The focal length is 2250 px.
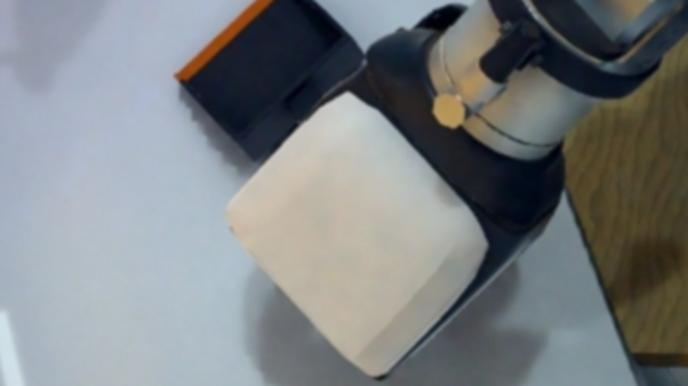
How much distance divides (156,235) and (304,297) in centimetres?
15.2

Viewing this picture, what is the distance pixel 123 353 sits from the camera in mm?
897

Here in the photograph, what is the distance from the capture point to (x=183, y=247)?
2.974ft

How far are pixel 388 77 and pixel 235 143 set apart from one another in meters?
0.195

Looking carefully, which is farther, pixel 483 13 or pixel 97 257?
pixel 97 257

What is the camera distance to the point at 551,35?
68.1 cm

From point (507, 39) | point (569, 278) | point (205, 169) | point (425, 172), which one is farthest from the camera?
point (205, 169)

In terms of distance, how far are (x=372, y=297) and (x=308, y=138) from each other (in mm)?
58

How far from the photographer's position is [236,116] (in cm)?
91.0

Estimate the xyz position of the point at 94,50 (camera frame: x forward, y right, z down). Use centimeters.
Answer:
(95.4, -10.6, -6.0)

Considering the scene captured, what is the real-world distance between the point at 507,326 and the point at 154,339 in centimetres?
14.4

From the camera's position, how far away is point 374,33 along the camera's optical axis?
91.5 cm

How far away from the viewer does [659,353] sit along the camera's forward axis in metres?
0.829

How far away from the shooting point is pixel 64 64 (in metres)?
0.956

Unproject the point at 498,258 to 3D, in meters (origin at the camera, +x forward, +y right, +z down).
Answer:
(0.739, 0.051, 0.022)

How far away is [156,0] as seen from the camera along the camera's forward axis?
953 mm

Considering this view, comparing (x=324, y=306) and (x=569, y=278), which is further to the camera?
(x=569, y=278)
